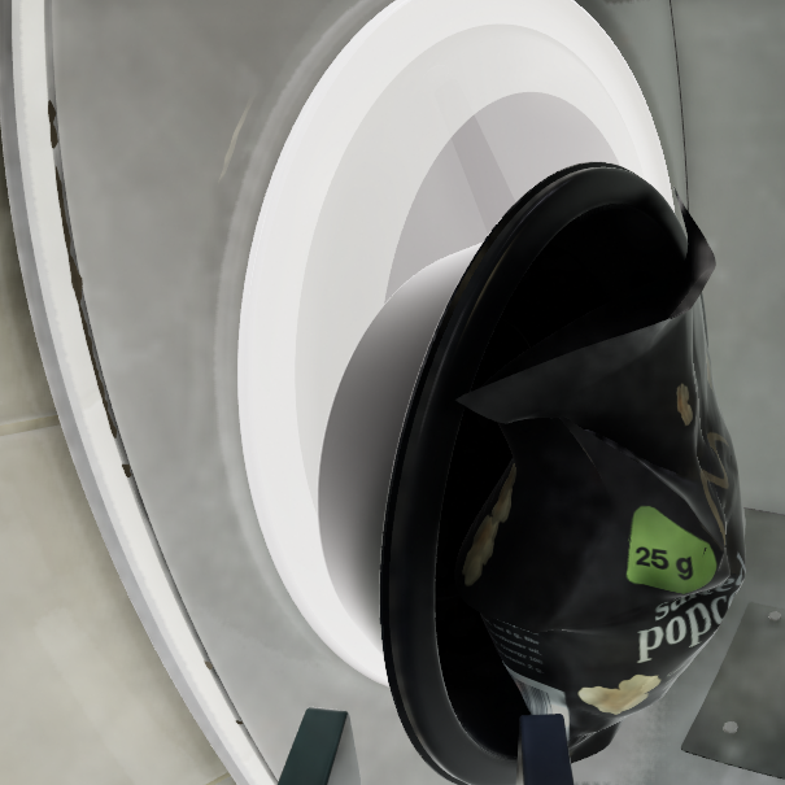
[INFO] the black snack bag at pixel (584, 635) distance (gripper tips): 5.0 cm.
[INFO] the spot at pixel (113, 741) distance (gripper tips): 13.9 cm.
